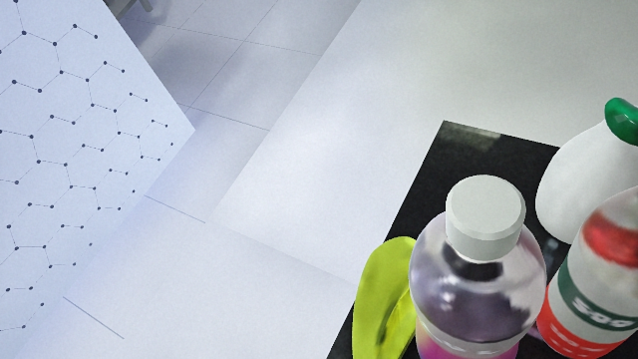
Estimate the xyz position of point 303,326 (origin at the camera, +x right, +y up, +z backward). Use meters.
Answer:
(-0.045, -0.433, -1.276)

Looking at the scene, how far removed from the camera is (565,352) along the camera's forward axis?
331mm

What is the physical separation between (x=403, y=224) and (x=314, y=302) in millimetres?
929

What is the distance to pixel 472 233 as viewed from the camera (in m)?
0.166

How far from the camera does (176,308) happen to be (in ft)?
4.608

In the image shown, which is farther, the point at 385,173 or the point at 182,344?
the point at 385,173

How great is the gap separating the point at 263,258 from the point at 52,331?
762 millimetres

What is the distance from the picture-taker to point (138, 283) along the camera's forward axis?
1492 millimetres

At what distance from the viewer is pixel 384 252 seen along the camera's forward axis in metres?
0.418

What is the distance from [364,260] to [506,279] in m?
1.180

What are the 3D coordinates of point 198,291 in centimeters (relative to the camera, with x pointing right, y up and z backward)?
(-39.3, -36.7, -142.0)

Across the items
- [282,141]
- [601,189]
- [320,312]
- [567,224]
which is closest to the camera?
[601,189]

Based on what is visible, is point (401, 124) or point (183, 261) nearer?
point (183, 261)

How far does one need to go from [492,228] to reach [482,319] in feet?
0.187

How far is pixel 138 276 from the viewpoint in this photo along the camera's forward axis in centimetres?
150.8

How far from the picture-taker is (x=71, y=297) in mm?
1524

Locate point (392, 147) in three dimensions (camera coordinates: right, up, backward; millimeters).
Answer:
(264, 117, -1562)

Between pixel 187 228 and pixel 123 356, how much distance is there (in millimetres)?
454

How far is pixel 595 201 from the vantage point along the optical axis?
0.335m

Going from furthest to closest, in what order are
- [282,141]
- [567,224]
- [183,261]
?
[282,141]
[183,261]
[567,224]

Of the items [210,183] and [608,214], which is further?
[210,183]

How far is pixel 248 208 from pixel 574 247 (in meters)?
1.368

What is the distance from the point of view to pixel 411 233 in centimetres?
43.7
